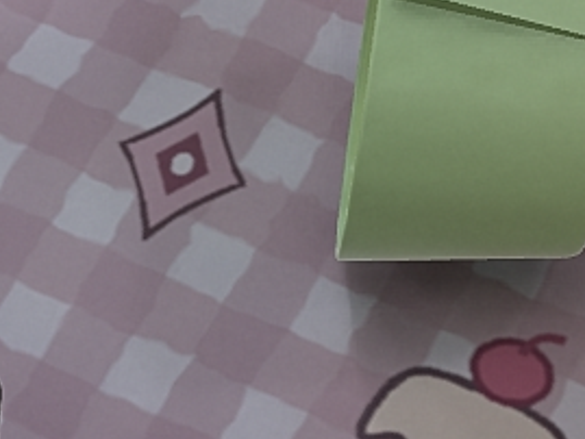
How far does the spot at x=420, y=120 lie from the point of view of this shot? Answer in a sentence.

The spot at x=420, y=120 sits 421mm from the camera.

What's the depth to the light green cup at x=499, y=70? Answer in a sentence.

The picture puts the light green cup at x=499, y=70 at a depth of 422mm.

Range to the spot at x=566, y=192? Answer in a sentence.

Looking through the camera, the spot at x=566, y=192 is about 430mm away.

In this picture, how far from the camera is the spot at x=509, y=251? Answer in a sentence.

Relative to the camera, the spot at x=509, y=251 sits at a depth of 443mm.

What depth would a depth sensor at the camera report for the spot at x=401, y=237? Answer in a sentence.

In camera coordinates, the spot at x=401, y=237 has a depth of 436mm.

Depth estimate for the spot at x=362, y=79, please. Answer in a sentence.

The range from the camera to the spot at x=362, y=79 is 482mm.

How far off is the spot at x=492, y=46 from whoever took this picture? Answer in a sentence.

The camera depth at the spot at x=492, y=46 is 422mm.

Please verify whether the lens is less than 710mm from the spot at x=399, y=133.

yes

